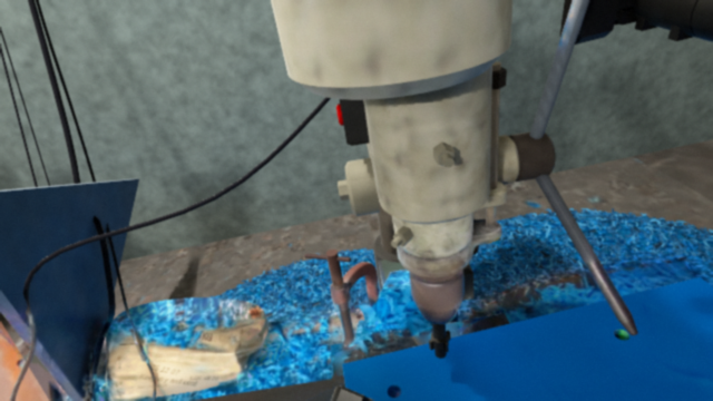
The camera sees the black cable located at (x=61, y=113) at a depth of 1.19 m.
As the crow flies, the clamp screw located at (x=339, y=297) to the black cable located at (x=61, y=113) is 1.08 m.
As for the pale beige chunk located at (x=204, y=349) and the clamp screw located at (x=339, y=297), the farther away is the pale beige chunk.
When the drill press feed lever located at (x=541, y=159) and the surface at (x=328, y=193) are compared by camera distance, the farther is the surface at (x=328, y=193).
